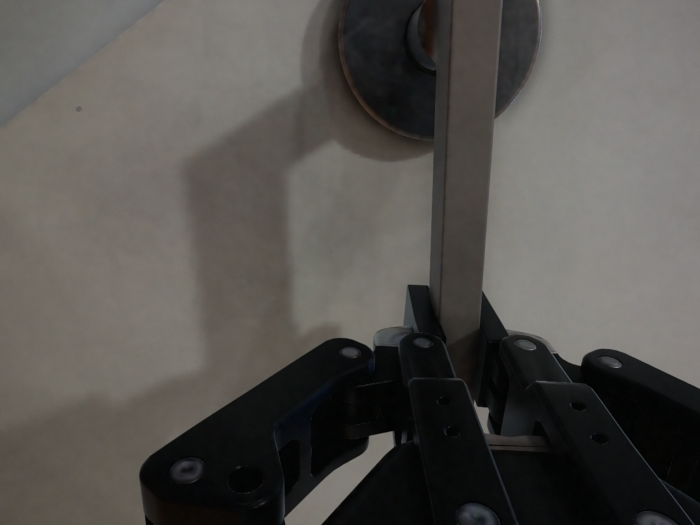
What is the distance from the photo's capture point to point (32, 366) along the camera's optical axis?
222 millimetres

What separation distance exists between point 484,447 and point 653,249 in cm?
15.8

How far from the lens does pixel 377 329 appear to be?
0.704 feet

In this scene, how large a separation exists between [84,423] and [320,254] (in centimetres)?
13.9

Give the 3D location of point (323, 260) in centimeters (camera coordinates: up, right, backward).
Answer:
(0.1, -1.1, -20.4)

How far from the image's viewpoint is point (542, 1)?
170mm

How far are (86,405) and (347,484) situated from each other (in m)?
0.128

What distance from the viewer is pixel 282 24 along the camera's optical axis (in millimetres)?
173

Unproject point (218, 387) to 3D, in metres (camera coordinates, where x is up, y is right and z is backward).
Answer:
(-0.056, -0.059, -0.226)

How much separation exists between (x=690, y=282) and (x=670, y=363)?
0.126 ft

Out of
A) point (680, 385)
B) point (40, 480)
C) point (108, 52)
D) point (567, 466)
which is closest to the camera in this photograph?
point (567, 466)

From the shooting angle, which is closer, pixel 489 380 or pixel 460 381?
pixel 460 381

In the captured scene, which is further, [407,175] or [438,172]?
[407,175]

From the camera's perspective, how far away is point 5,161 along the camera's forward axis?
19.0 cm

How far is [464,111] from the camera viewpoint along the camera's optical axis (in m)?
0.120

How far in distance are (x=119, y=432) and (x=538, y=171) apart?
0.713 ft

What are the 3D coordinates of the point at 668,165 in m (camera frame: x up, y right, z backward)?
(0.037, 0.120, -0.189)

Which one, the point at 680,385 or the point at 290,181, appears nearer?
the point at 680,385

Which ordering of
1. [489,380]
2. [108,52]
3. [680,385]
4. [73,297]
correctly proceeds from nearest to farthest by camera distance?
[680,385]
[489,380]
[108,52]
[73,297]

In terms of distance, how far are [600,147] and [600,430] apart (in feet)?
0.432

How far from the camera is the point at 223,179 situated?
0.630ft

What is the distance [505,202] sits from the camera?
0.639ft

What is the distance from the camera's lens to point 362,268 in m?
0.205
